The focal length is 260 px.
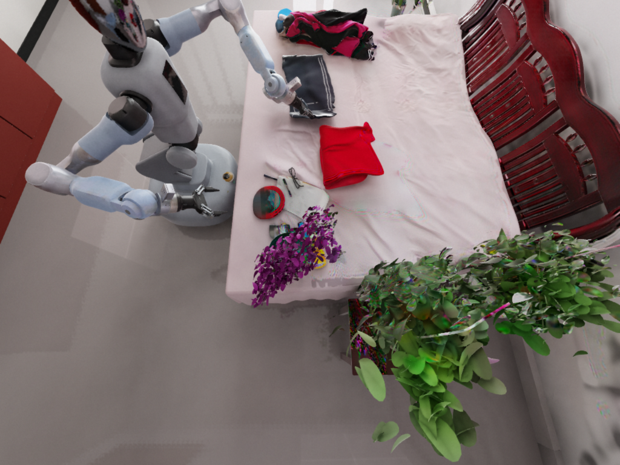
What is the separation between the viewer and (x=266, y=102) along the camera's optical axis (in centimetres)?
156.7

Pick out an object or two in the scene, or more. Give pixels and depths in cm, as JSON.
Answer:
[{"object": "bushy green houseplant", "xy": [440, 339], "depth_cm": 68.2}, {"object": "folded red garment", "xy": [347, 154], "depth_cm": 135.5}, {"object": "green leafy plant", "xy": [511, 281], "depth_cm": 88.1}]

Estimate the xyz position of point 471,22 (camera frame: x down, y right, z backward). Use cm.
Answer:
(-144.2, 111.3, -176.0)

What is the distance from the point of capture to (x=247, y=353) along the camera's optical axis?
60.69 inches

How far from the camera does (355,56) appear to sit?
1719 millimetres

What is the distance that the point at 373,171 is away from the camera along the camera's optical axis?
131.2 cm

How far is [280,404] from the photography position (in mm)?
1454

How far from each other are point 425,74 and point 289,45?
938mm

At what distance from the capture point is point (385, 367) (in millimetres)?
1102

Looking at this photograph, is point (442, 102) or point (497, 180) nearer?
point (497, 180)

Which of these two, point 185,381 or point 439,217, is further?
point 185,381

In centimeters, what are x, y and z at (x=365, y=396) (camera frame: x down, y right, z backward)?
(94.9, 32.0, -147.9)

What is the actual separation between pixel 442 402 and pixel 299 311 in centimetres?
108.9

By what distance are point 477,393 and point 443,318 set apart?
125.1 cm

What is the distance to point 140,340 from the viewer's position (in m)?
1.55

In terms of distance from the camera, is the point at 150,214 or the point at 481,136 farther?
the point at 481,136

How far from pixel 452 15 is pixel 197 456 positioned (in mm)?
3206

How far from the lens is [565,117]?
1.18 metres
